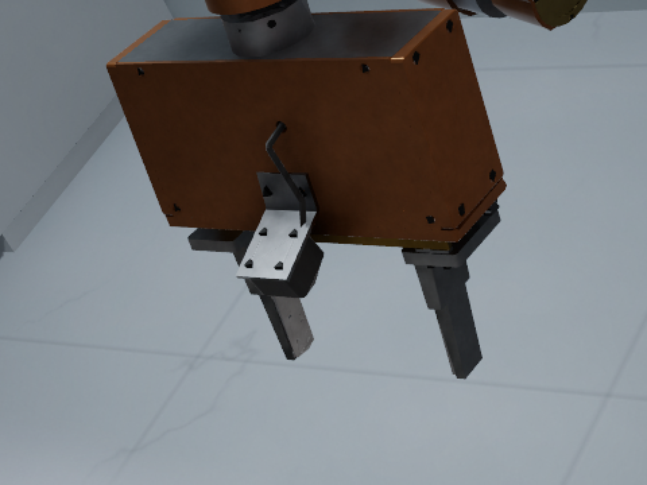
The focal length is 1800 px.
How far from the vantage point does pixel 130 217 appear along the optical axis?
8.928 feet

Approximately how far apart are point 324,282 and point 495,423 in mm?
418

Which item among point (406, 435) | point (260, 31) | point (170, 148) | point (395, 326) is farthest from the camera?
point (395, 326)

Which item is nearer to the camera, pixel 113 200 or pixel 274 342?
pixel 274 342

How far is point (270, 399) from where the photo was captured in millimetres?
2263

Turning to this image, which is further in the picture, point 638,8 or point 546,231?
point 638,8

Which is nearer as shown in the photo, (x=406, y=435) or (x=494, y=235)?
(x=406, y=435)

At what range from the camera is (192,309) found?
8.127 feet

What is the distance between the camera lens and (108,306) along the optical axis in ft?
8.41

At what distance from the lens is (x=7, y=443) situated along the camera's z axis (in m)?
2.41

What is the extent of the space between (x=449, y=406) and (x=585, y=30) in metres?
0.74

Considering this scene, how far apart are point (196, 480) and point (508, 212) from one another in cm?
54.2

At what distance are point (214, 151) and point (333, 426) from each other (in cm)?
143.6

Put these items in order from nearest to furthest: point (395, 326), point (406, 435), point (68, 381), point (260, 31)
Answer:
point (260, 31) < point (406, 435) < point (395, 326) < point (68, 381)

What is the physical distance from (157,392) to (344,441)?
0.33m

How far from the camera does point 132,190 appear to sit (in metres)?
2.78

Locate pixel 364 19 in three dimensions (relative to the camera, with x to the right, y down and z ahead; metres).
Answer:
(0.017, -0.090, 0.728)

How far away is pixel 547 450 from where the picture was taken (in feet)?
6.57

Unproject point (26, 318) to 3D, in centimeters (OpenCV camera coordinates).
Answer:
(-43.3, 11.1, 262.3)

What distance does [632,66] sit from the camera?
250.1cm

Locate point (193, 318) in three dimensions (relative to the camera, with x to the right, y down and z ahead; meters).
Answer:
(-0.178, 0.104, 2.459)

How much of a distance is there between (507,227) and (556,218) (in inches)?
2.61

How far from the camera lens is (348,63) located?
0.70 meters
